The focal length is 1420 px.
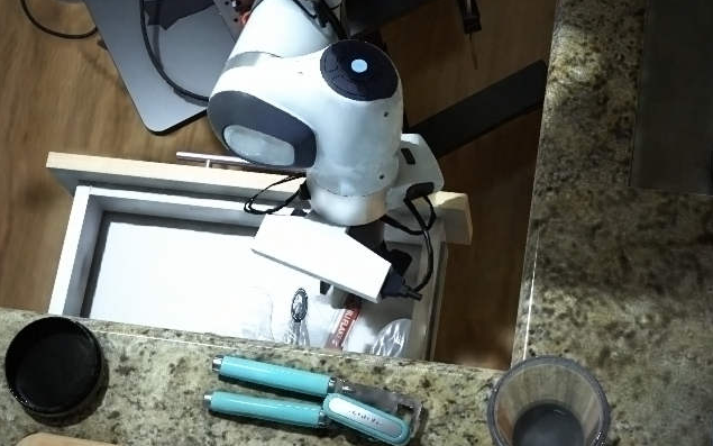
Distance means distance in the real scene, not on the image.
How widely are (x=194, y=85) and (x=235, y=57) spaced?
1.157ft

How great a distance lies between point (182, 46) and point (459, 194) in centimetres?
40.4

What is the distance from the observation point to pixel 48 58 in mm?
2524

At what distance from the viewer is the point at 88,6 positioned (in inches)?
67.12

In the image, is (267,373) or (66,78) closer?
(267,373)

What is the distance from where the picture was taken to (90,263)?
5.264 ft

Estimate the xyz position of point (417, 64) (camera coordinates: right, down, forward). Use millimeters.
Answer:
(104, -271, 2429)

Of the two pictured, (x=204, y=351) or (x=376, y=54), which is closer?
(x=376, y=54)

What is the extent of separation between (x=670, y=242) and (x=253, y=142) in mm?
429

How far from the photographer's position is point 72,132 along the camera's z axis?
247.2cm

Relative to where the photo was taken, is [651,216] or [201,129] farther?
[201,129]

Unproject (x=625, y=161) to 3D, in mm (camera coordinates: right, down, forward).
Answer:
(272, -62, 1434)

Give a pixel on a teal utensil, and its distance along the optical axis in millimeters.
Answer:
(362, 401), 1377 millimeters

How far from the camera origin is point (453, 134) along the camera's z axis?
2.299m

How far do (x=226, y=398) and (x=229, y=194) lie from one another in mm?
263

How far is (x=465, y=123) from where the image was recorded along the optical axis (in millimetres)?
2302

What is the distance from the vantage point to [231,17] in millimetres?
1661

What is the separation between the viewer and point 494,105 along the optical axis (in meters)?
2.306
